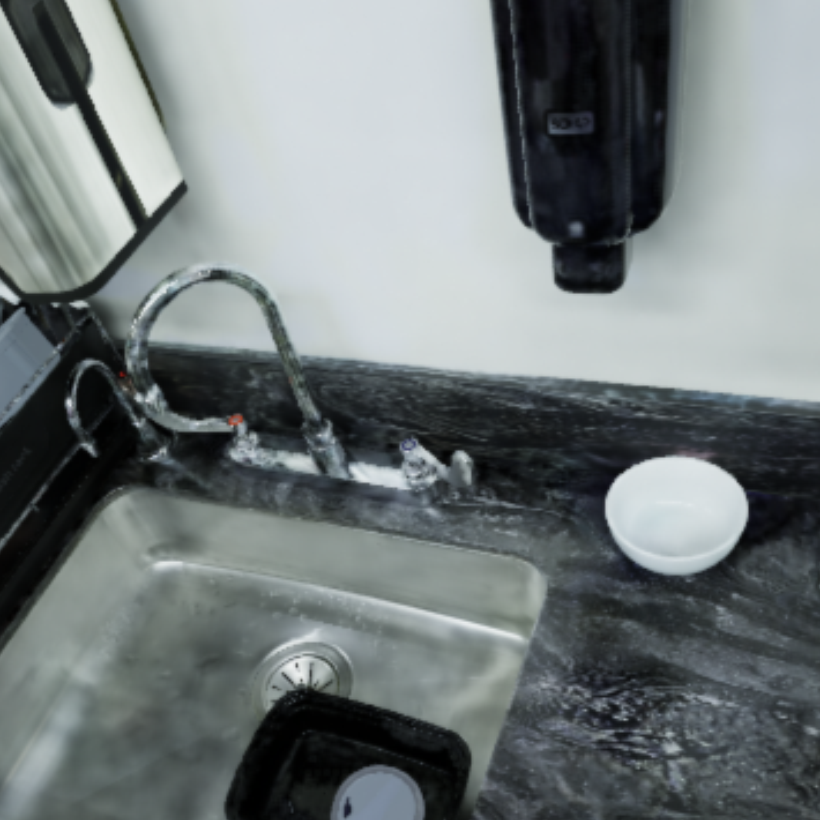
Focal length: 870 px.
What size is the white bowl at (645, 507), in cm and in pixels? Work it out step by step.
Actual size ≈ 11.6 cm
Opposite edges: (605, 516), (747, 516)
Size in pixels = 747 − 605 = 142 px
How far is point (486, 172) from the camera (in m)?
0.679
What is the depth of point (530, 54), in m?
0.484
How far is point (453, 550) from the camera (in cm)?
86.7
